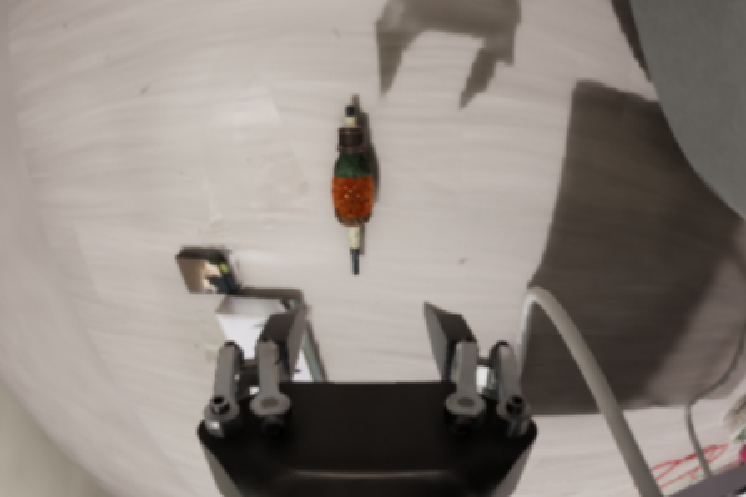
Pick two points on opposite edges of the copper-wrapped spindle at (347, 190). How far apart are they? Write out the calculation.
Physical size ≈ 3.6 cm
Edges: (332, 190), (373, 190)
Size in pixels = 373 - 332 = 41 px
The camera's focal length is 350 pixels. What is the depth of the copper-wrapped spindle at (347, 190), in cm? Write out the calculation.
Depth = focal length * physical size / size in pixels = 350 * 3.6 / 41 = 30.7 cm
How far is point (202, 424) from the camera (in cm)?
8.4
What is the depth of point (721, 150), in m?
0.133
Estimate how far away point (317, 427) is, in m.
0.087
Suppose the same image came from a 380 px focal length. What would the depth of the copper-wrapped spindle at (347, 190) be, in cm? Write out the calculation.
Depth = focal length * physical size / size in pixels = 380 * 3.6 / 41 = 33.4 cm
